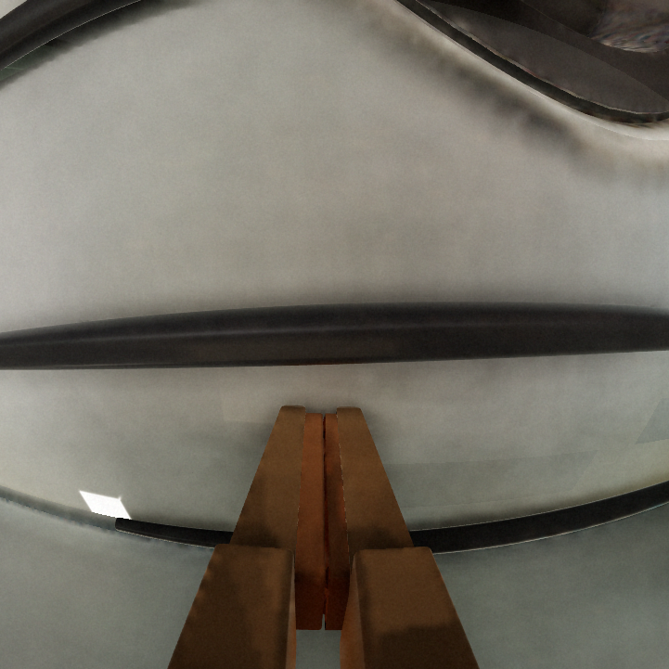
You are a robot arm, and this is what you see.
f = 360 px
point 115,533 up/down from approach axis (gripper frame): 0.04 meters down
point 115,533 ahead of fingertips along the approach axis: 0.01 meters
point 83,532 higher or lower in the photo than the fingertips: lower
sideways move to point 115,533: 0.06 meters to the left
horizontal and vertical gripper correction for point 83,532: 0.08 meters to the left / 0.05 meters down
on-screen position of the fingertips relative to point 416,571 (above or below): above
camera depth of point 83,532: 0.09 meters
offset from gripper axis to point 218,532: 0.03 meters to the left / 0.03 meters down
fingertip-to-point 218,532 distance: 0.04 meters
